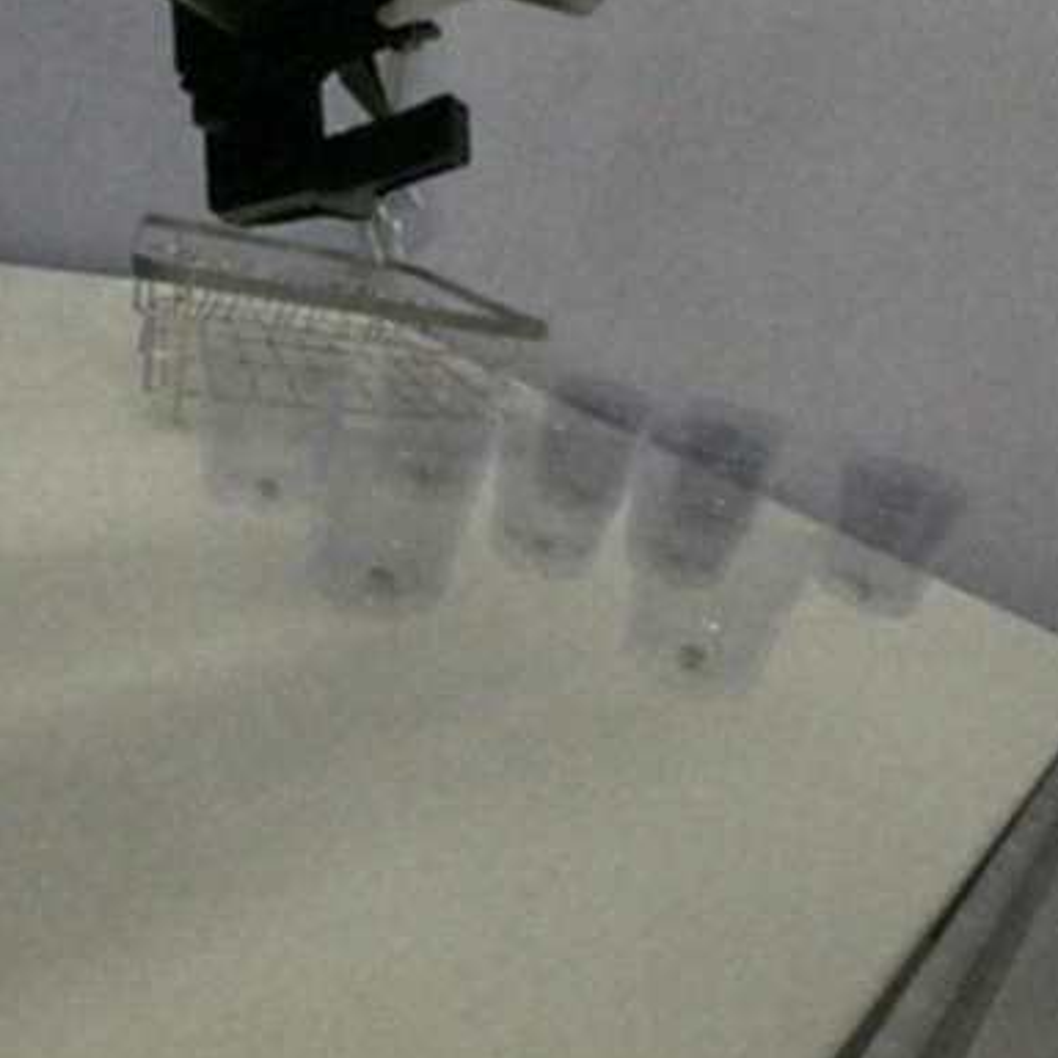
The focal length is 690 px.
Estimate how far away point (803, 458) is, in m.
0.658
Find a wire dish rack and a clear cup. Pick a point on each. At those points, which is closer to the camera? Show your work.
Wire dish rack: pixel (276, 290), depth ≈ 46.6 cm
Clear cup: pixel (546, 467), depth ≈ 36.4 cm
Compare the depths: 36.4 < 46.6
Closer to the camera: clear cup
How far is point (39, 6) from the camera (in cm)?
84.8
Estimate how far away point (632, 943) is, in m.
0.193
